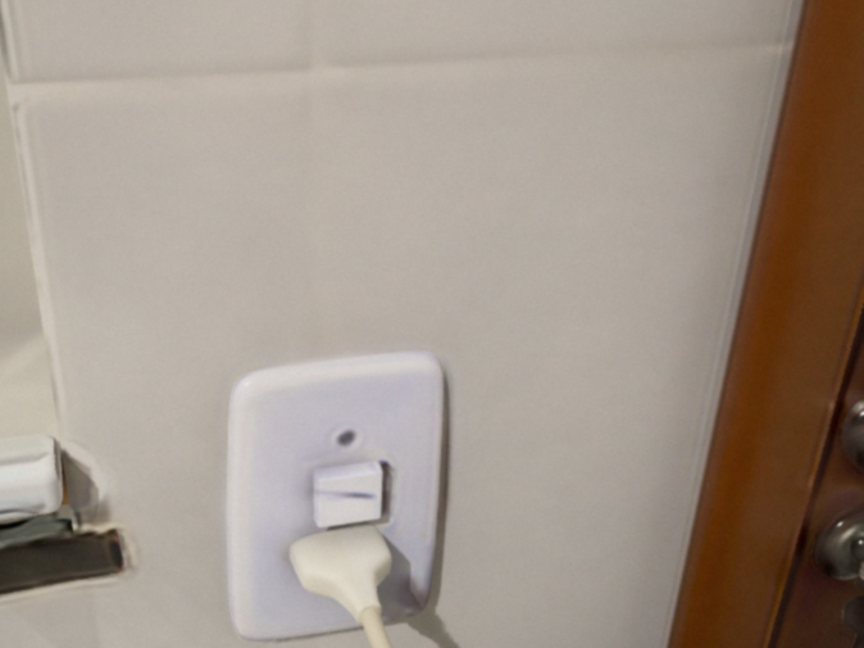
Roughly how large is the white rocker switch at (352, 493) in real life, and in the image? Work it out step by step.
True span: about 2.5 cm
Edges: (314, 499), (381, 489)
Apparent span = sqrt((381 - 314)^2 + (499 - 489)^2) = 68 px
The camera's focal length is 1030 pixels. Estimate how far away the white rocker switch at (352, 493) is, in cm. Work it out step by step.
Distance = focal length * true span / apparent span = 1030 * 2.5 / 68 = 37.9 cm
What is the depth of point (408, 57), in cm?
31.5
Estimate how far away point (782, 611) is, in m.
0.503
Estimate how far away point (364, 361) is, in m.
0.359
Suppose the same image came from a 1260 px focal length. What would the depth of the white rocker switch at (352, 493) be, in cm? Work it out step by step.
Distance = focal length * true span / apparent span = 1260 * 2.5 / 68 = 46.3 cm
